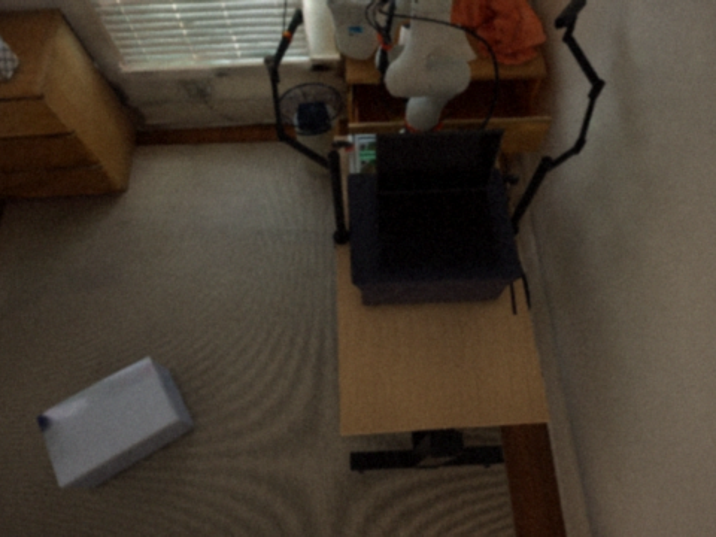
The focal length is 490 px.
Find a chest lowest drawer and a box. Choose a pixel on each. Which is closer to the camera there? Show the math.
Chest lowest drawer: pixel (57, 178), depth ≈ 243.3 cm
Box: pixel (112, 409), depth ≈ 191.2 cm
Depths: 191.2 < 243.3
Answer: box
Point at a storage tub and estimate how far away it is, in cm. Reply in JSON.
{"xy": [443, 288], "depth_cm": 145.2}
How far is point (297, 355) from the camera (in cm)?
223.7
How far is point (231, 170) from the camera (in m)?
2.674
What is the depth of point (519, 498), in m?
1.986
